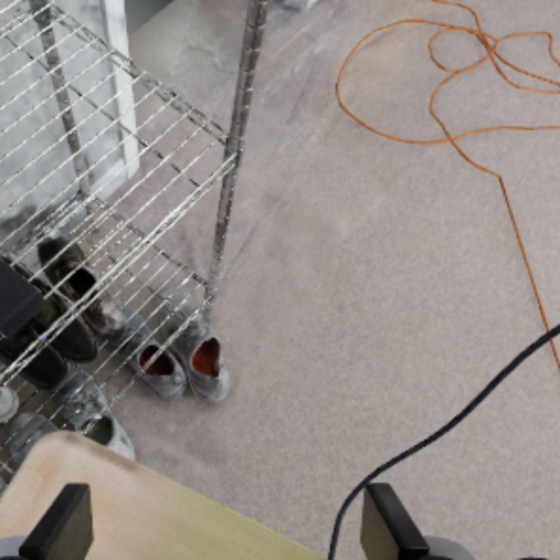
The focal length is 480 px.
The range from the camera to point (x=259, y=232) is 1.40 m.
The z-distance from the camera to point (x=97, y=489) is 0.31 m.
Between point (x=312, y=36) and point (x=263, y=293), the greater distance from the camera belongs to point (x=312, y=36).
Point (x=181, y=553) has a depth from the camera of 0.30 m.
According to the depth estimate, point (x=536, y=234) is 1.61 m from the camera.
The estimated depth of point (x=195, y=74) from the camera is 1.63 m.
